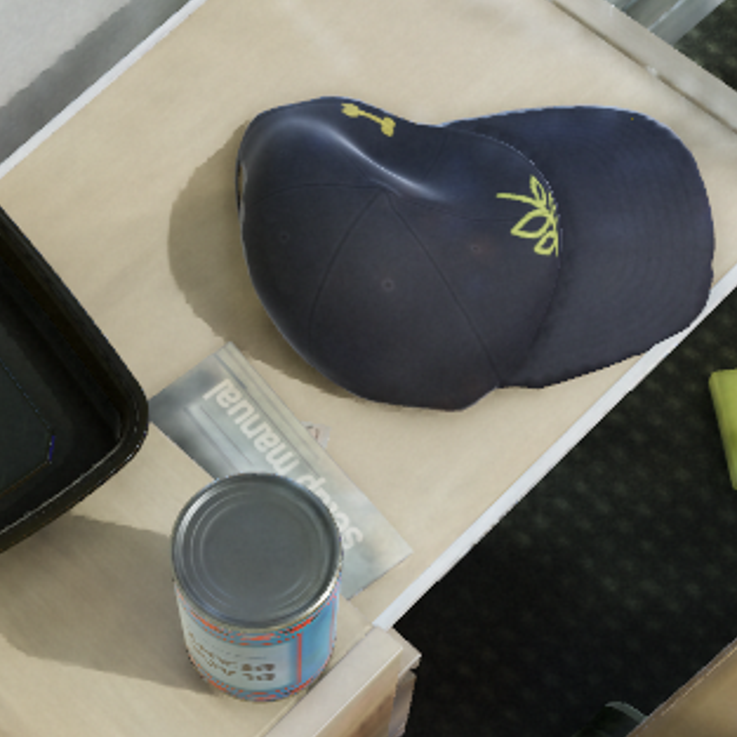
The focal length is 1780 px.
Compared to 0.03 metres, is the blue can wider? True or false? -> true
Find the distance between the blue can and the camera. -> 0.771 metres
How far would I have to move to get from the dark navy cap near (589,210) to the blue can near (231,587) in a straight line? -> 0.334 metres
